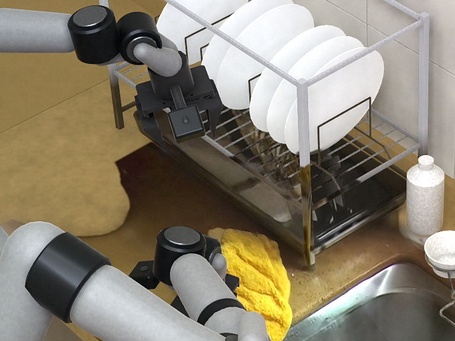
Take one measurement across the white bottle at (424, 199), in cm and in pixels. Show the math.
Physical size ~ 5.7 cm
Edge pixels: (406, 199), (443, 199)
Size in the image = 443 - 406 = 37 px
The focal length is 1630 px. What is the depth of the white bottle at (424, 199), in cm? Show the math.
Depth = focal length * physical size / size in the image = 1630 * 5.7 / 37 = 251.1 cm
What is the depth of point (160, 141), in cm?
230.0
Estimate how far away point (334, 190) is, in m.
2.642
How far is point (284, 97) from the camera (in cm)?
242.4
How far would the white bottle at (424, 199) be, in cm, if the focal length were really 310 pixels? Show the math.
Depth = focal length * physical size / size in the image = 310 * 5.7 / 37 = 47.8 cm
